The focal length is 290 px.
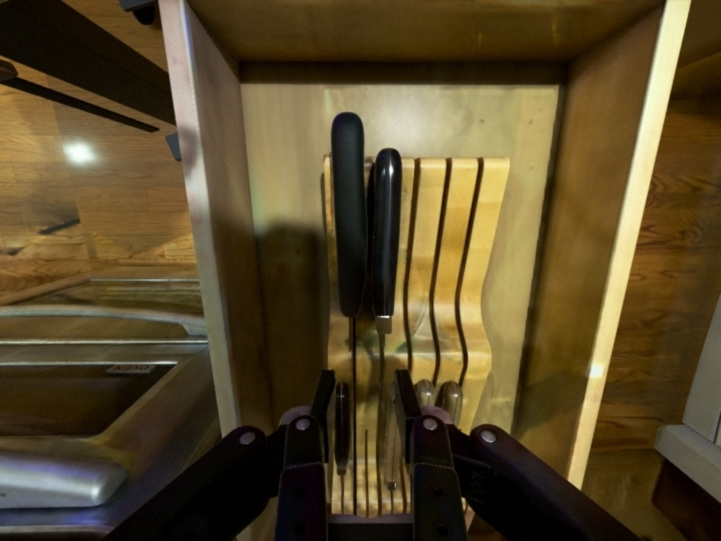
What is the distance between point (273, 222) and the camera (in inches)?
10.09

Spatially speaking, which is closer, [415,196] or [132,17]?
[415,196]

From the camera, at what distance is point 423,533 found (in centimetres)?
6.3

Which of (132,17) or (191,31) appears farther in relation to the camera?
(132,17)

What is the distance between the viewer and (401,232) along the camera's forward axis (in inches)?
8.91

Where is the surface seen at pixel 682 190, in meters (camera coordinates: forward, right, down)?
(1.055, 1.190, -0.295)

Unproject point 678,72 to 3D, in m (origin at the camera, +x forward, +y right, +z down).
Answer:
(0.810, 0.901, -0.562)

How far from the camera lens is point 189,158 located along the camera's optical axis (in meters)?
0.172

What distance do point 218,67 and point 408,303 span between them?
22.6cm

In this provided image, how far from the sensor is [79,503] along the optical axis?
0.718 ft

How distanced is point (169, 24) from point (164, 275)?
0.912 m

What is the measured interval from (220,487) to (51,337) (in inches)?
25.68

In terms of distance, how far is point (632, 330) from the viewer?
1.181 metres

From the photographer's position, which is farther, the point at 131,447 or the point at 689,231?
the point at 689,231

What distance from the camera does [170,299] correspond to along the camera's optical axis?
704 mm

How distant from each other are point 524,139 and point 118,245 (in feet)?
4.179

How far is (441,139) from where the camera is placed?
0.242 metres
